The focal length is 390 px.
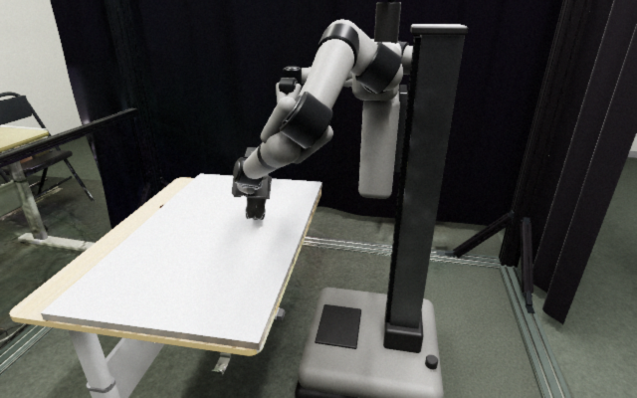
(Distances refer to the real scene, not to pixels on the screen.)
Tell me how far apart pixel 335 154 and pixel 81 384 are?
171.7 centimetres

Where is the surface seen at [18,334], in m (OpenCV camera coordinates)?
(-1.285, 0.582, 1.654)

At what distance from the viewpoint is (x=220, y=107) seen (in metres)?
2.219

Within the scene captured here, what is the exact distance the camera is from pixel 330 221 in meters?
2.566

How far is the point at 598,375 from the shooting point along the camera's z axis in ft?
4.903

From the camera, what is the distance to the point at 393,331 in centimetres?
131.1

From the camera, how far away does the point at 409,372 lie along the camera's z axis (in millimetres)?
1261

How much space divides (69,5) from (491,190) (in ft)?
7.900

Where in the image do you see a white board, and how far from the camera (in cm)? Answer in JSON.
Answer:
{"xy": [217, 294], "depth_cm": 90.2}

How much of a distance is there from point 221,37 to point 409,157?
56.96 inches

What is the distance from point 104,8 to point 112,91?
15.99 inches

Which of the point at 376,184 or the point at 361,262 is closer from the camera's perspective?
the point at 376,184

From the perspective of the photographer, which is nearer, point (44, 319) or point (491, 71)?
point (44, 319)

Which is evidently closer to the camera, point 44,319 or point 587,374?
point 44,319

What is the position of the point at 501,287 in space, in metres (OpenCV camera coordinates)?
(0.930, 0.449, 1.966)

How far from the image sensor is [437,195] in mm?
1093

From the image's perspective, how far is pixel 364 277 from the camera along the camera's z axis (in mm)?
2037

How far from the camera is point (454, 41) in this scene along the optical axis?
0.915 m
